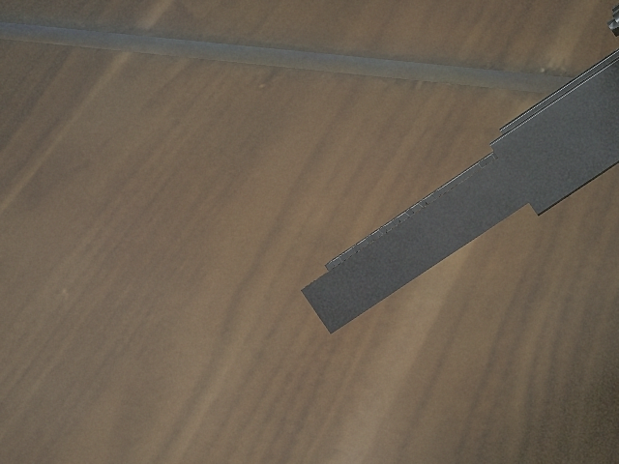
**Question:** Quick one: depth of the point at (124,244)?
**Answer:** 863 mm

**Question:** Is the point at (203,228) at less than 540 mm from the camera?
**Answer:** nope

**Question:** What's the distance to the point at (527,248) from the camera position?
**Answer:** 841 mm

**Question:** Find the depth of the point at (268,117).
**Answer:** 928 mm

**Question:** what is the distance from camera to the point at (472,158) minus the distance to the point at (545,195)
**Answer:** 347 mm

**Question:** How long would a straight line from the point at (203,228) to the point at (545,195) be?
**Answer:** 334 mm

